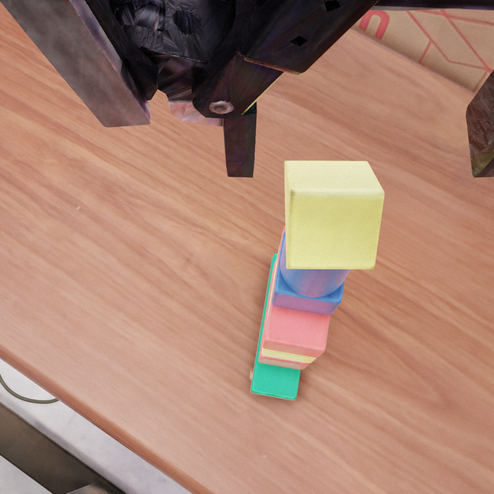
- Please give the horizontal and the vertical move that line up the jaws with point [282, 287]. Report lengths in m.
- 0.016 metres left, 0.019 metres down
- Would a 0.2 metres advance of the TCP along its approach vector fall short of point [282, 287]?
A) No B) Yes
- A)
- Report the distance point [281, 348] lies ahead of the fingertips along the gripper's heading.
A) 0.139 metres B) 0.290 metres
- A)
- In the wrist camera's image, what's the vertical gap between point [346, 241] and the gripper's pointing direction? Report lengths in m.
- 0.018 metres down
- Does the TCP fall short of point [346, 241] after 0.01 metres along its heading?
A) No B) Yes
- B)
- Compared with the jaws, is point [281, 348] on the left or the right?
A) right B) left
- B)
